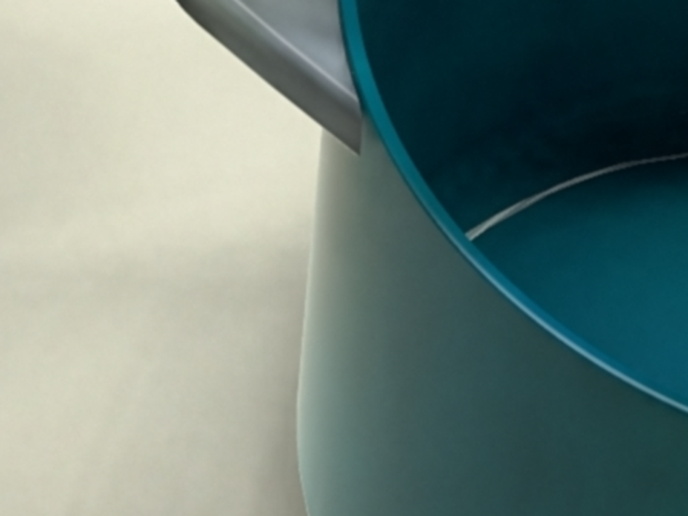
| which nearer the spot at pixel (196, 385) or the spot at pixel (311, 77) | the spot at pixel (311, 77) |
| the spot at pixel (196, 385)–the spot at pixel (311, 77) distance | 3.3 inches |
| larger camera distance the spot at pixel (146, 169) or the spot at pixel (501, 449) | the spot at pixel (146, 169) |
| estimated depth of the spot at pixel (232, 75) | 23.1 inches |
